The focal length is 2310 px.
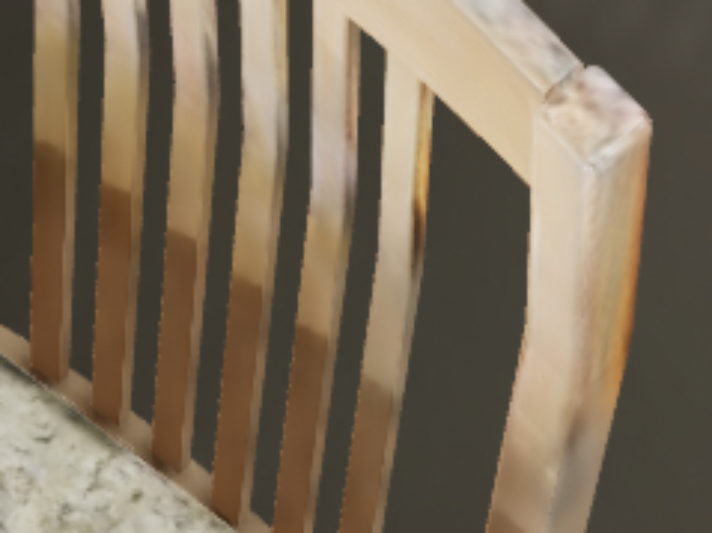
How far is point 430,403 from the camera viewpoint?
78.70 inches

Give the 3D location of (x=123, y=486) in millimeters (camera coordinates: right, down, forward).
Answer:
(-83, 79, 827)

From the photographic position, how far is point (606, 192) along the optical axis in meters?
0.792

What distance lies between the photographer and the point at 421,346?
6.680 ft

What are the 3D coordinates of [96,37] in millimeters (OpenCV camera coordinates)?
(-258, -229, 2289)

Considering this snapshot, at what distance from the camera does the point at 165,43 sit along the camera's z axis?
227.9cm

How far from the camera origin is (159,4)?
2.313m

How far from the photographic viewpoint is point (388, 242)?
971 mm

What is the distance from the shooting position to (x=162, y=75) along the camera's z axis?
225.2 centimetres

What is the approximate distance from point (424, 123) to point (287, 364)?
1139mm

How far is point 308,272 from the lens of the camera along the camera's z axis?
1036 mm

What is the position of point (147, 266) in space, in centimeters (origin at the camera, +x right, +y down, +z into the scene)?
(-19.0, 0.0, 210.6)

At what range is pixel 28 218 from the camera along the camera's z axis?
7.048 ft
